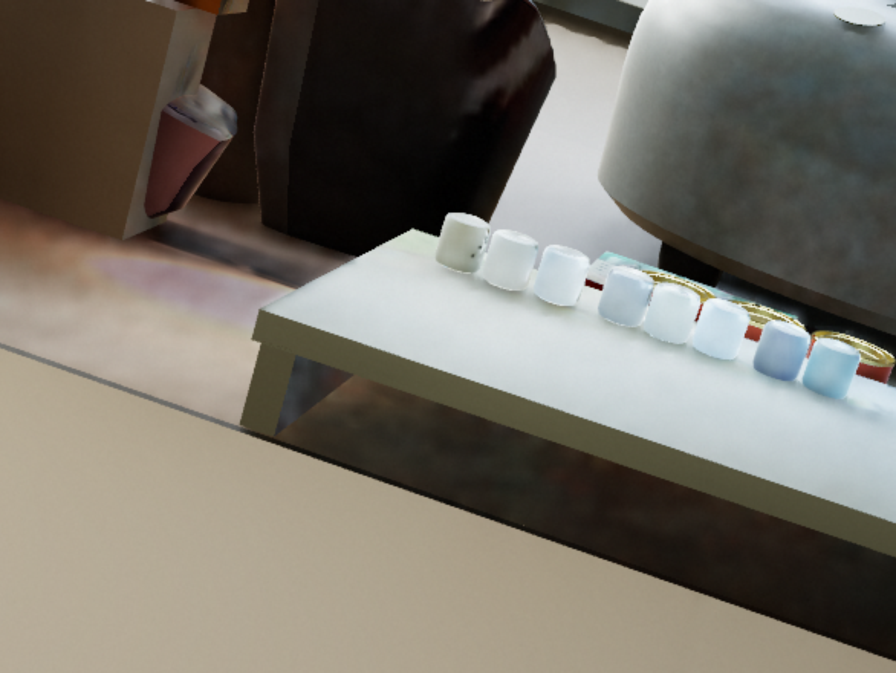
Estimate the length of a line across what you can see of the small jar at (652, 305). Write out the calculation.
Real span ≈ 5.5 cm
Endpoints: (604, 288), (693, 320)
Apparent span = √((693 - 604)² + (320 - 288)²) = 95 px
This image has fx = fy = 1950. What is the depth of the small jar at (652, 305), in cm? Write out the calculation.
Depth = focal length × real span / apparent span = 1950 × 5.5 / 95 = 112.9 cm
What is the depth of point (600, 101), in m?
2.469
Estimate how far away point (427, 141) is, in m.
1.294
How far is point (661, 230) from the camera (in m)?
1.469
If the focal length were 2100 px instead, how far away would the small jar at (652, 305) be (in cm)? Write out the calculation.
Depth = focal length × real span / apparent span = 2100 × 5.5 / 95 = 121.6 cm
